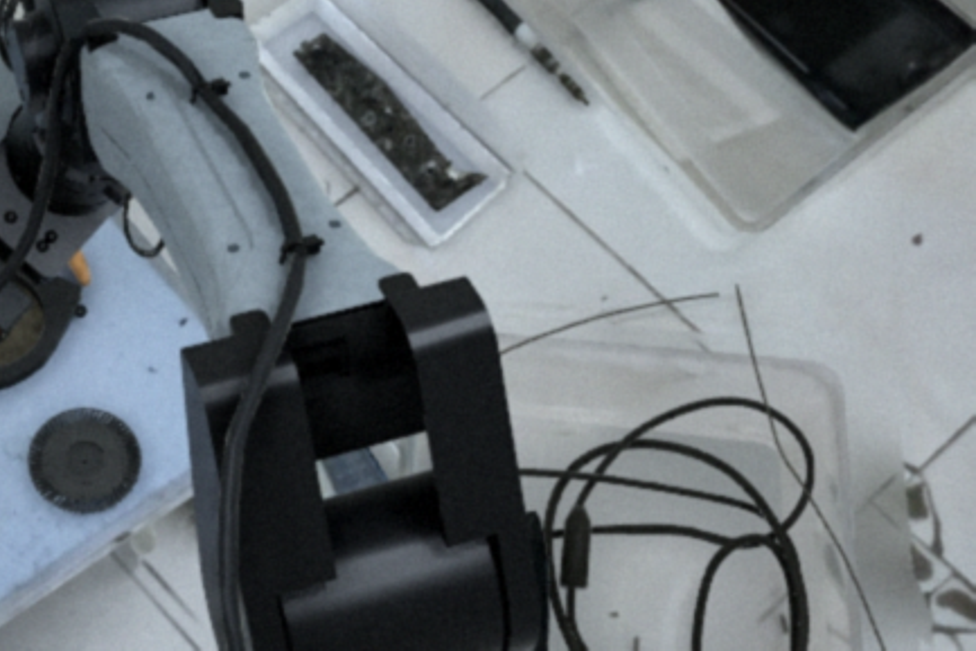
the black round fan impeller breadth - 0.06 meters
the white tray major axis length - 0.22 meters
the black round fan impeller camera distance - 1.10 meters
